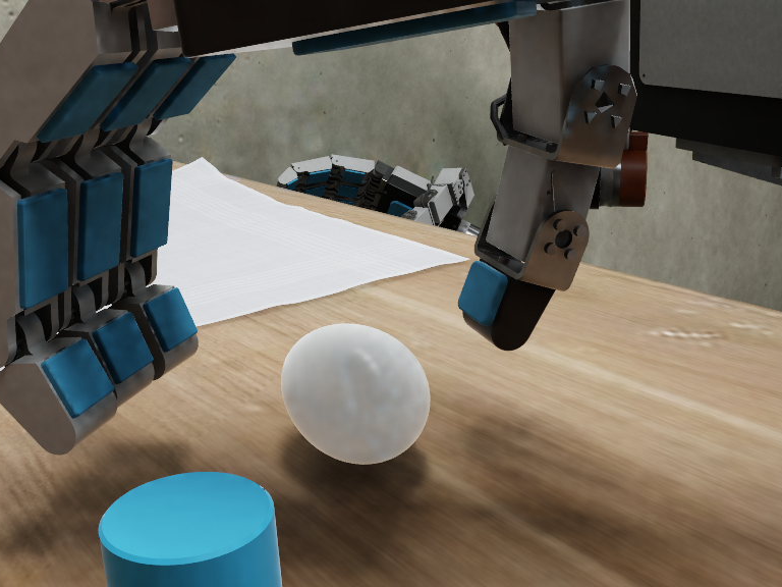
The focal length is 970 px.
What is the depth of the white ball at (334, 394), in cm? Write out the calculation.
Real size ≈ 5.0 cm
Edges: (282, 394), (429, 394)
Size in the image = 429 - 282 = 147 px
Depth = focal length · real size / size in the image = 970 · 5.0 / 147 = 33.0 cm
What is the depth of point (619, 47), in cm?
30.0
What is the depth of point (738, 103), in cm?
92.8
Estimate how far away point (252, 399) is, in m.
0.399
